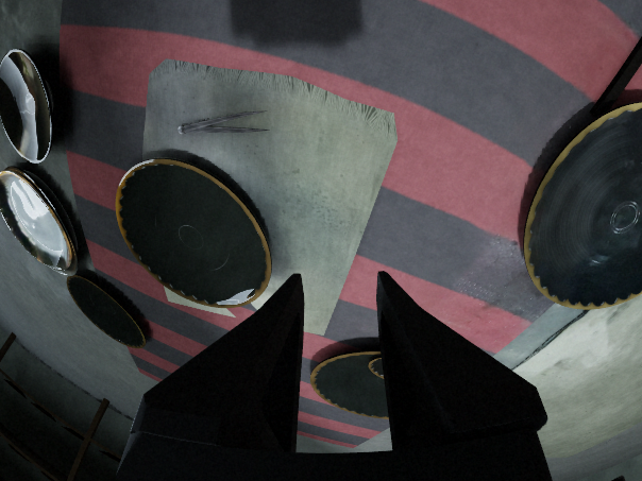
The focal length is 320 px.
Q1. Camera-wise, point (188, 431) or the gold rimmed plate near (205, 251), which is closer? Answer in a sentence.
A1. Point (188, 431) is the nearer one.

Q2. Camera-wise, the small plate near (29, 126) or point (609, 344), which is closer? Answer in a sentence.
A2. The small plate near (29, 126) is the nearer one.

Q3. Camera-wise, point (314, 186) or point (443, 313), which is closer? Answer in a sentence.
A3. Point (314, 186) is the nearer one.

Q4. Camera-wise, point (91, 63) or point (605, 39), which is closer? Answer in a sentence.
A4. Point (605, 39) is the nearer one.

